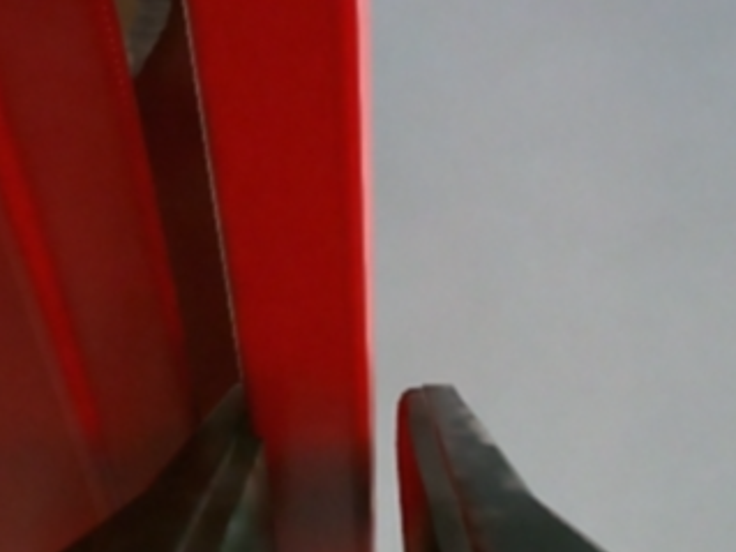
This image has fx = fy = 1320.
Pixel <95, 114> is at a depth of 97 mm.
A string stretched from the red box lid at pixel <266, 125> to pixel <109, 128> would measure 13 mm.
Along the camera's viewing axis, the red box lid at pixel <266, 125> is 94 mm out.
